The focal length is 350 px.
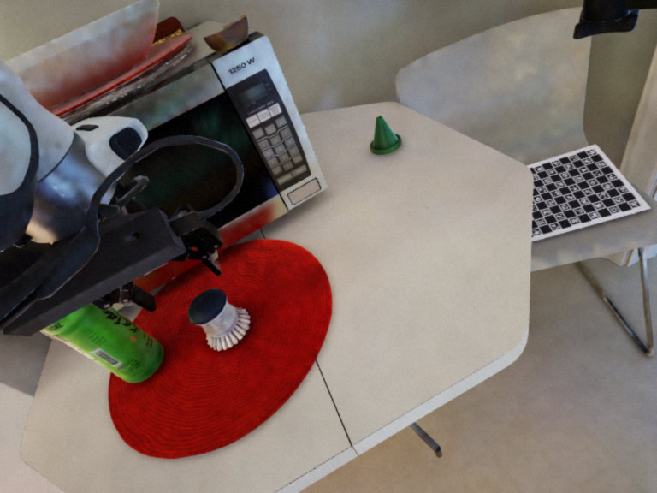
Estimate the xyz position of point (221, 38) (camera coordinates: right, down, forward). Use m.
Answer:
(-0.144, -0.278, 0.465)

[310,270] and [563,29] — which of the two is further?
[563,29]

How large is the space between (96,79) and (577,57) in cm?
100.2

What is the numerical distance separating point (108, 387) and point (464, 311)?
21.09 inches

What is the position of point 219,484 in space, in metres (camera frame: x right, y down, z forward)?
(-0.120, 0.262, 0.381)

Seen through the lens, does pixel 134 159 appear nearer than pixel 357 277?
Yes

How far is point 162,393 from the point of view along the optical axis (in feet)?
1.601

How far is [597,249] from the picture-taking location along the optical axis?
2.319ft

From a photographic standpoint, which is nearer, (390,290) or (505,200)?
(390,290)

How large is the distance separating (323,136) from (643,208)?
2.366 feet

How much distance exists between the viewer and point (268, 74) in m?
0.519

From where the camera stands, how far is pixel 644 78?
835mm

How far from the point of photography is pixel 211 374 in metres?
0.483

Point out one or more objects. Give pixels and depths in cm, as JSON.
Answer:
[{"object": "checkered board", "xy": [578, 179], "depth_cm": 79.8}, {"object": "dish scrub brush", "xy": [216, 314], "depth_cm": 46.6}, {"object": "green cone", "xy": [383, 132], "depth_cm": 72.2}, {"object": "translucent whitish kitchenware", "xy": [46, 71], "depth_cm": 45.7}]

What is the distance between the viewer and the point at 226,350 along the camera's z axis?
50.4 centimetres

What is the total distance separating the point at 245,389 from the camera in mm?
450

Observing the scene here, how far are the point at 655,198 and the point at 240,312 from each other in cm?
115.1

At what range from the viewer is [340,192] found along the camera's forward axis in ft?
2.283
